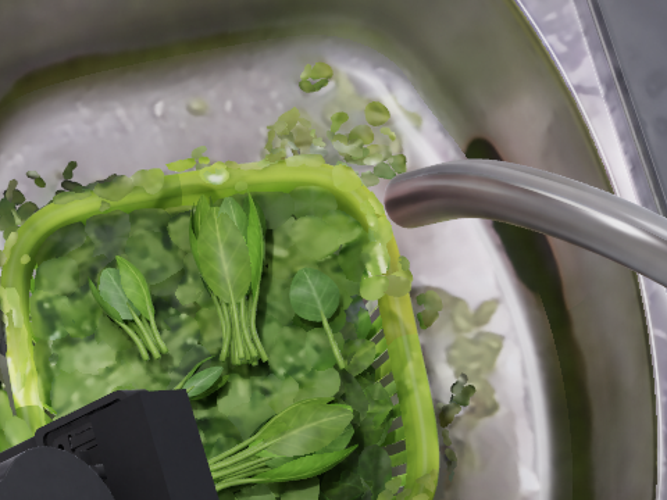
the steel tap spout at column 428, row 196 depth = 1.0 m
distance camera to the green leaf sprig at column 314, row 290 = 1.4 m
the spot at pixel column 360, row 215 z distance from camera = 1.5 m
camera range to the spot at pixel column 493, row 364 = 1.5 m
